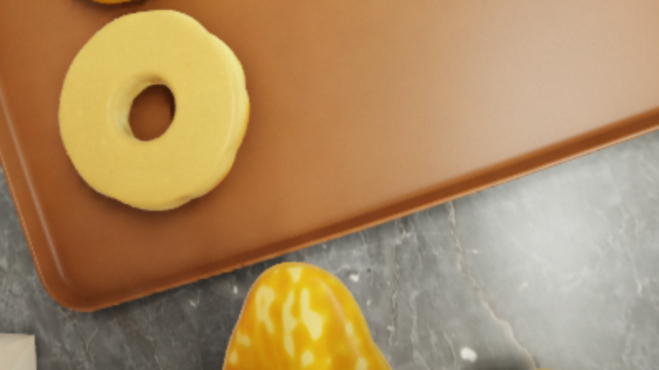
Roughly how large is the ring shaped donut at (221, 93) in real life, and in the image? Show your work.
True span ≈ 10.0 cm
Edge pixels: (117, 198), (190, 16)
Apparent span = √((190 - 117)² + (198 - 16)²) = 196 px
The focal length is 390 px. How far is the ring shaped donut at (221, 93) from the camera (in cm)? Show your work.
Depth = focal length · true span / apparent span = 390 · 10.0 / 196 = 19.9 cm
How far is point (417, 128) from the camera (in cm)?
20.1
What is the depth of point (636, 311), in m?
0.192
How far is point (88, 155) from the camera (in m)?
0.205
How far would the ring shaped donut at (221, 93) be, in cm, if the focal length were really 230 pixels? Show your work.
Depth = focal length · true span / apparent span = 230 · 10.0 / 196 = 11.7 cm
